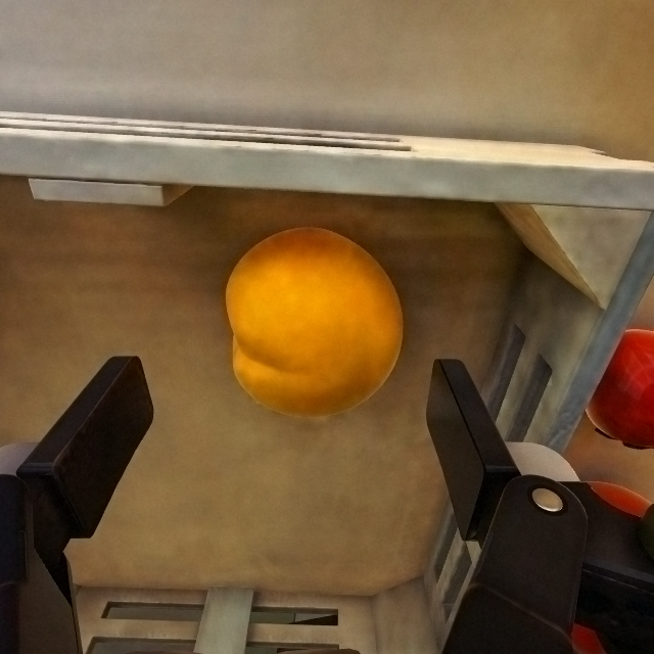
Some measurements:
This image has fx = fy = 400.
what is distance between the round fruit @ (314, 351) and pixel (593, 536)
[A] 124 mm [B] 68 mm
B
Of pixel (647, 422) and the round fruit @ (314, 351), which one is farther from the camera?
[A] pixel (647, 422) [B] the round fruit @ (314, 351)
A
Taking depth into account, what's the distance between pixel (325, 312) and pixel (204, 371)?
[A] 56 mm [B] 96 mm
B
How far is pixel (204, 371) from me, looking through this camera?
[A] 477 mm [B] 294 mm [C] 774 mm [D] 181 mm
D
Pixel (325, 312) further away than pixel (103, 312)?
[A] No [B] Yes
A
